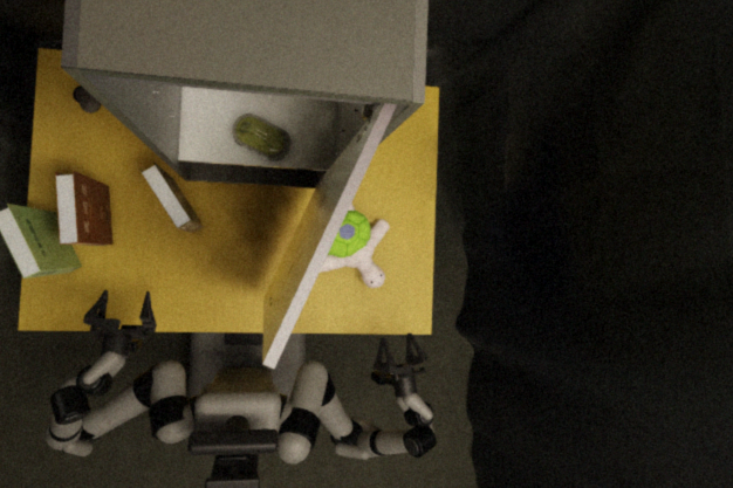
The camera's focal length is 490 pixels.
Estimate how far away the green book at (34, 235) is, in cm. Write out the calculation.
Physical size ≈ 19.3 cm
Opposite edges: (19, 206), (54, 274)
Size in pixels = √((54 - 19)² + (274 - 206)²) = 76 px
Distance = focal length · physical size / size in pixels = 490 · 19.3 / 76 = 124.4 cm
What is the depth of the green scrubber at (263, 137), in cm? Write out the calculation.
Physical size ≈ 14.0 cm
Opposite edges: (234, 123), (289, 150)
Size in pixels = √((289 - 234)² + (150 - 123)²) = 61 px
Distance = focal length · physical size / size in pixels = 490 · 14.0 / 61 = 112.5 cm
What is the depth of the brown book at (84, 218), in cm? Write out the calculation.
Physical size ≈ 17.5 cm
Opposite edges: (81, 174), (86, 245)
Size in pixels = √((86 - 81)² + (245 - 174)²) = 71 px
Distance = focal length · physical size / size in pixels = 490 · 17.5 / 71 = 120.8 cm
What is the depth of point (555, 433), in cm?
162.7
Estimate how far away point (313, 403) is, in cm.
119.3
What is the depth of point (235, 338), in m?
1.997
